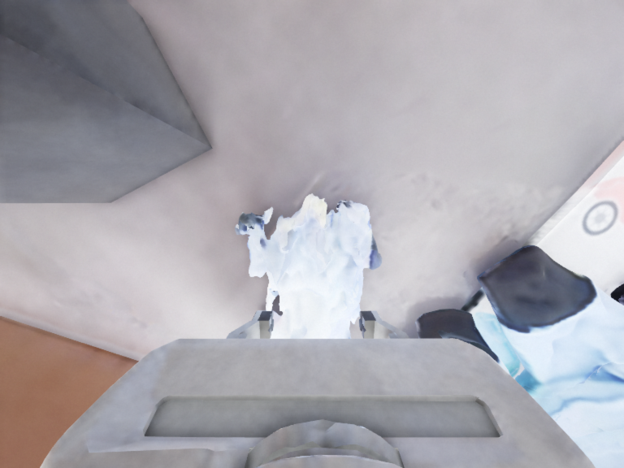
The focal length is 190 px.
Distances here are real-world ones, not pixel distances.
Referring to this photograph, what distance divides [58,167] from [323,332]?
249 millimetres

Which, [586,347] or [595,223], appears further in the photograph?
[595,223]

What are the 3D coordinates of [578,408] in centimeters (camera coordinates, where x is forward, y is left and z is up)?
(19.8, -27.8, -18.2)

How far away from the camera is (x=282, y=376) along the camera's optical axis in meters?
0.10

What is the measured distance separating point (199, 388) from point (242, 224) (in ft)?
0.42

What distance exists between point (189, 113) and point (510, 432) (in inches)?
12.30

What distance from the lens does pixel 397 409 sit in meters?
0.08

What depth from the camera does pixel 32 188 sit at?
0.15m

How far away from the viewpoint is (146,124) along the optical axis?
0.14m

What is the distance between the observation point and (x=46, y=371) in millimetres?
213

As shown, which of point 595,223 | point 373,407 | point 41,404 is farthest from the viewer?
point 595,223

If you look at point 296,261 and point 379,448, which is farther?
point 296,261

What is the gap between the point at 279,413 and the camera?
0.08 m

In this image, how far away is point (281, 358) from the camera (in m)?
0.11

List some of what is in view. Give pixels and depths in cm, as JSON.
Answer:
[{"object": "light blue glove", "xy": [324, 286], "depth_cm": 18.8}]

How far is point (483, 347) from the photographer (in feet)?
0.66

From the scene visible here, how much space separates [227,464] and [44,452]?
253mm

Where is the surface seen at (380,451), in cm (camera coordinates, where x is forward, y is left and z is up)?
(6.1, -2.2, -7.0)
